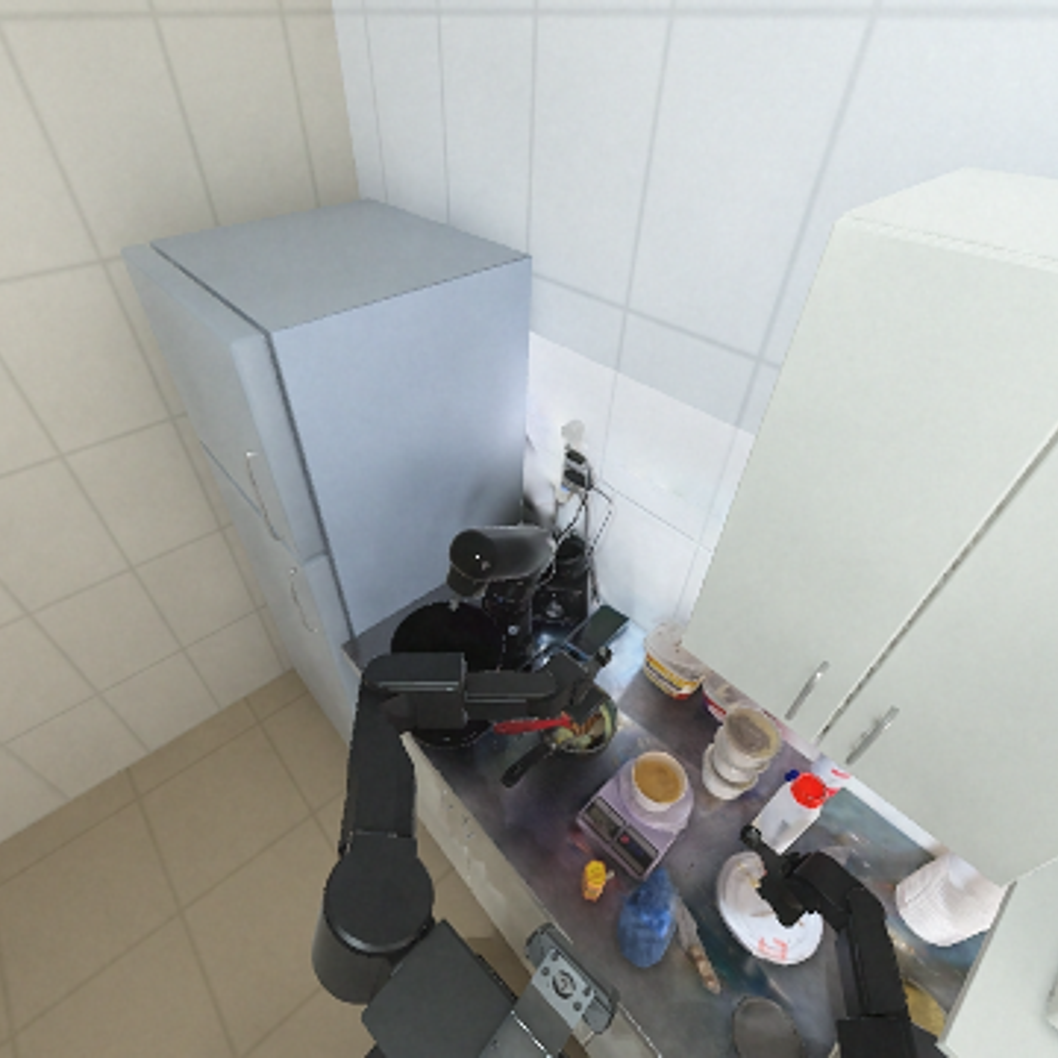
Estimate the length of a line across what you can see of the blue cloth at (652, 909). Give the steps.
Actual size ≈ 15.1 cm
Edge pixels: (629, 957), (669, 876)
Size in pixels = √((669 - 629)² + (957 - 876)²) = 90 px
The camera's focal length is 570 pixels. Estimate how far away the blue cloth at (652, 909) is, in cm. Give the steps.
Distance = focal length · actual size / size in pixels = 570 · 15.1 / 90 = 95.6 cm
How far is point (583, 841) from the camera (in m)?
1.094
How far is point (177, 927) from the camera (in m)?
1.738
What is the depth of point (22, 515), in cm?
144.8
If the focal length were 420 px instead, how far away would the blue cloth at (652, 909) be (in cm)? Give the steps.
Distance = focal length · actual size / size in pixels = 420 · 15.1 / 90 = 70.5 cm
